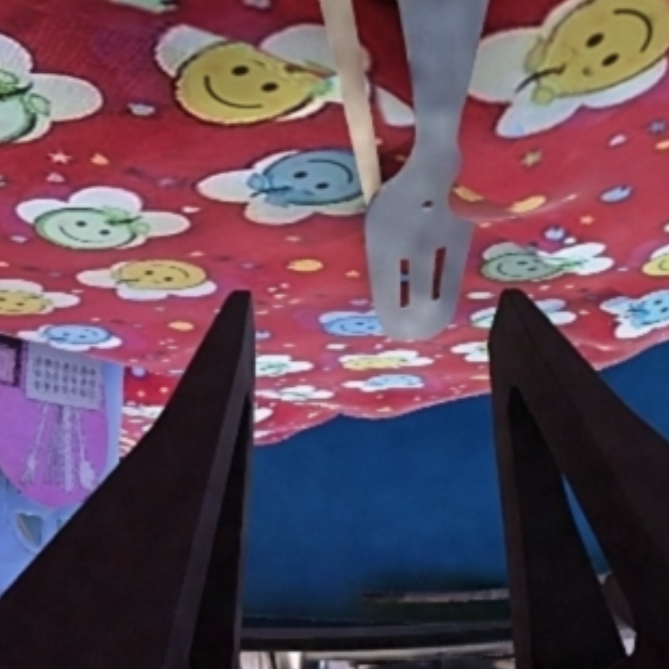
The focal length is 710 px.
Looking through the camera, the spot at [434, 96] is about 11.1 centimetres away.
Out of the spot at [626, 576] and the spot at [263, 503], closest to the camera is the spot at [626, 576].
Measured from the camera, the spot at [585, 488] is 7.8 centimetres away.
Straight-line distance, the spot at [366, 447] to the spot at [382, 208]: 65.4 centimetres.
